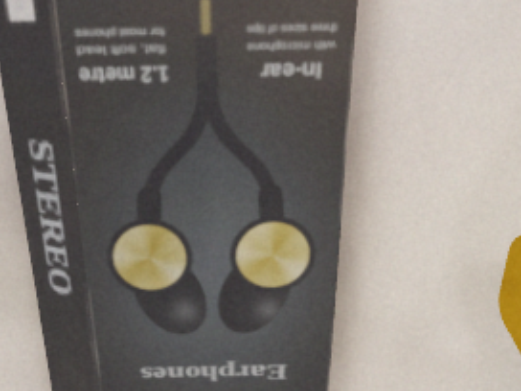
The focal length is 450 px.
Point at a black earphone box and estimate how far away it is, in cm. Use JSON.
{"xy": [211, 68], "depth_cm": 10.9}
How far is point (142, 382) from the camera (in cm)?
13.8
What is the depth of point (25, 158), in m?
0.121
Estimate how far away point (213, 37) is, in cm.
10.6
